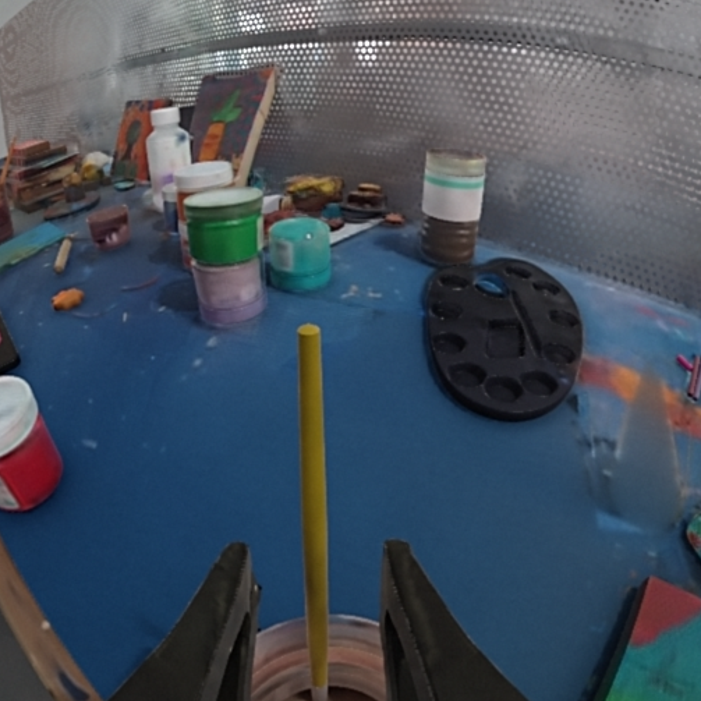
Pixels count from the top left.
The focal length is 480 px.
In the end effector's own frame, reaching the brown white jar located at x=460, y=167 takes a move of 14.5 cm right, 3.1 cm up and 40.4 cm forward.
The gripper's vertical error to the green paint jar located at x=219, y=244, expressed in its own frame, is 1.8 cm down.
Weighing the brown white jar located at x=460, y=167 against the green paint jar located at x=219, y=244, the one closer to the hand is the green paint jar.
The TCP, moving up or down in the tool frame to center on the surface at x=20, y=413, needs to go 5.2 cm down.
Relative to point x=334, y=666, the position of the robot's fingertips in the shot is higher.
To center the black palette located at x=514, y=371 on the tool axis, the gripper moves 14.4 cm right and 8.5 cm down.
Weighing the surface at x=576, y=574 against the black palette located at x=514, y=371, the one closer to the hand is the surface at x=576, y=574.
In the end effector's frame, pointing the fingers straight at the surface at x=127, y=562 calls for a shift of 9.6 cm left and 11.6 cm down.
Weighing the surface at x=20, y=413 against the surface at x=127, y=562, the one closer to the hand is the surface at x=127, y=562.
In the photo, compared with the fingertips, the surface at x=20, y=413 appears higher.
